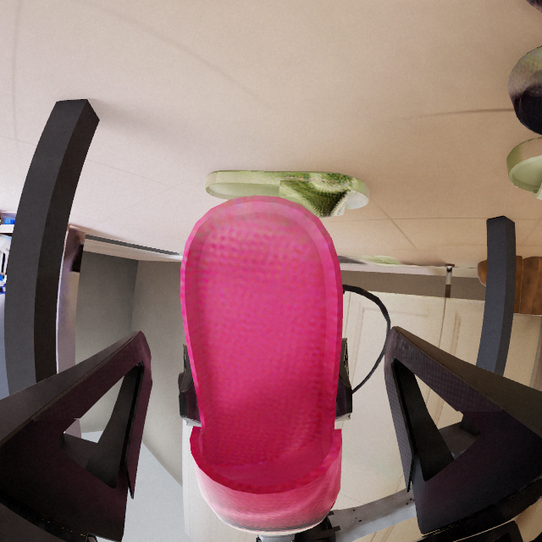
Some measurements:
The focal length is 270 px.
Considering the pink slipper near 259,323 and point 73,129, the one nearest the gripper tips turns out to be the pink slipper near 259,323.
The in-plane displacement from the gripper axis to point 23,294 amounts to 22 cm to the left and 3 cm down.
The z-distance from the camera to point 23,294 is 17 cm.
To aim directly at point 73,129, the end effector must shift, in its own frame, up.
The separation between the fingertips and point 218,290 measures 4 cm.
